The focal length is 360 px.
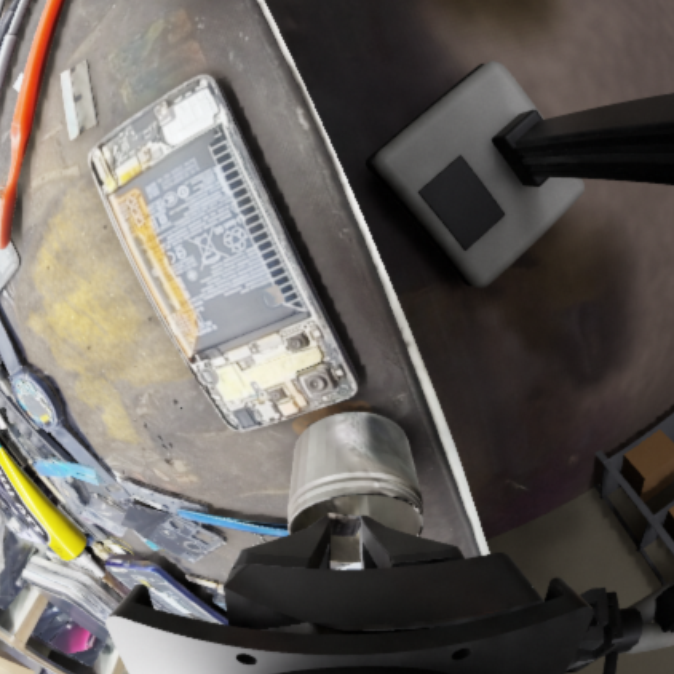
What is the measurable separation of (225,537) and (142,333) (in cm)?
16.6

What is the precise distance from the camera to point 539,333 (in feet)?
3.920

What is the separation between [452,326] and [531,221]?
44.7cm

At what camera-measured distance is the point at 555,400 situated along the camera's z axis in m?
1.326

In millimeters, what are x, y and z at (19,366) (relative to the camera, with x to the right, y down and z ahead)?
(-206, 31, 175)

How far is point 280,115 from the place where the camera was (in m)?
0.128

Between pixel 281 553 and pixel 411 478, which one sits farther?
pixel 411 478

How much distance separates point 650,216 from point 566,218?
0.468 meters

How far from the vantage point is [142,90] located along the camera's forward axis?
0.120 metres

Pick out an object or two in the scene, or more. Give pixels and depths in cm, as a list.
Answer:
- smartwatch (34,400): 18.2 cm

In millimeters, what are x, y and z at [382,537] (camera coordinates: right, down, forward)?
(14, 65, 104)

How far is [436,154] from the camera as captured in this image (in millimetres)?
782

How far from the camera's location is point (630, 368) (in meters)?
1.285

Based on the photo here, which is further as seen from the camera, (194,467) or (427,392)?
(194,467)

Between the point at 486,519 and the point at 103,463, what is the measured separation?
1.915m

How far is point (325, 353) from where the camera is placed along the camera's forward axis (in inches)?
6.42

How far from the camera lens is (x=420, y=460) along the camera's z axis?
0.665 ft
